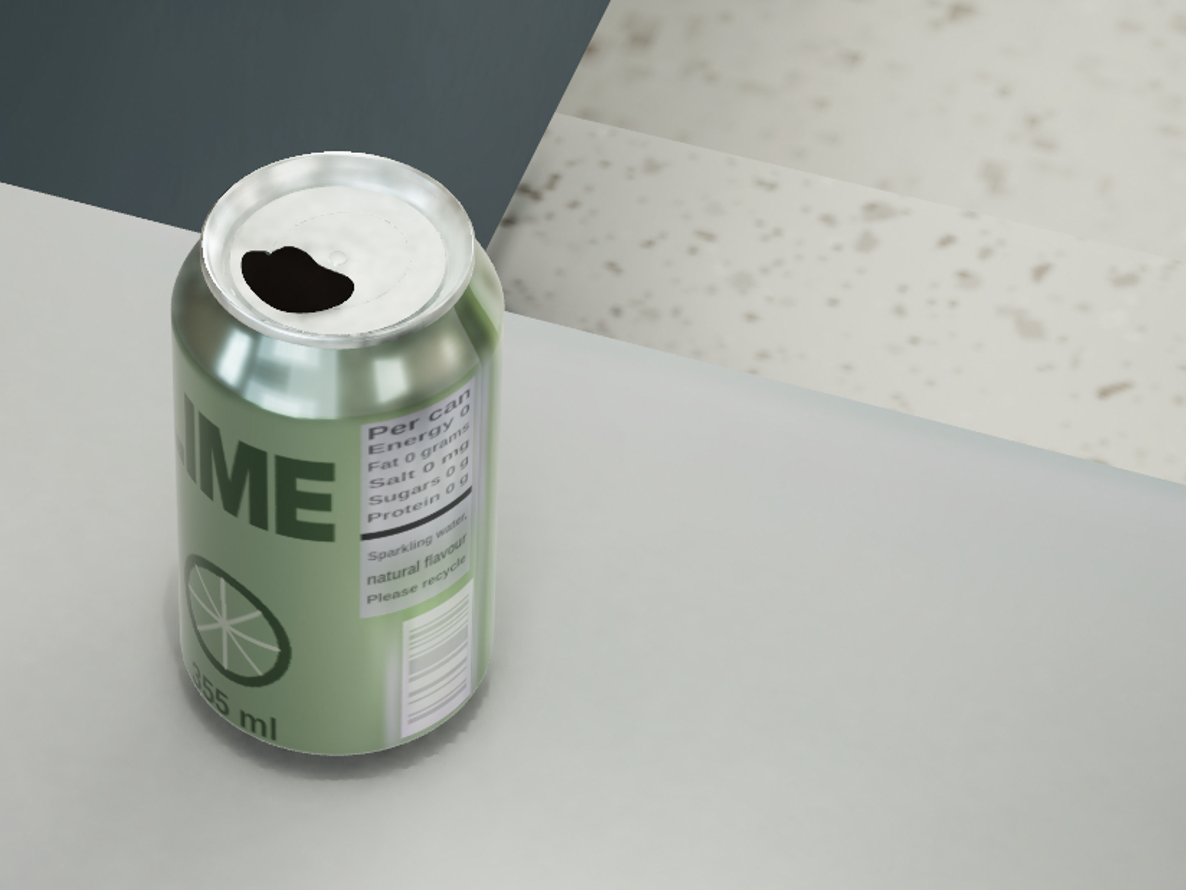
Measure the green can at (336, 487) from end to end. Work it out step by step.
Physical size: about 12.5 cm
Edge pixels: (336, 152), (336, 756)
Apparent size = 756 - 152 = 604 px
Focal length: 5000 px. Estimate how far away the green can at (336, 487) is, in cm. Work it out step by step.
Depth = focal length * physical size / apparent size = 5000 * 12.5 / 604 = 103.5 cm
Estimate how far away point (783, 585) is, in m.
1.065
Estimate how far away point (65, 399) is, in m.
1.103
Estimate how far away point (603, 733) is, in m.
1.034
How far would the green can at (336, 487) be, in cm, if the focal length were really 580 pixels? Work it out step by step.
Depth = focal length * physical size / apparent size = 580 * 12.5 / 604 = 12.0 cm
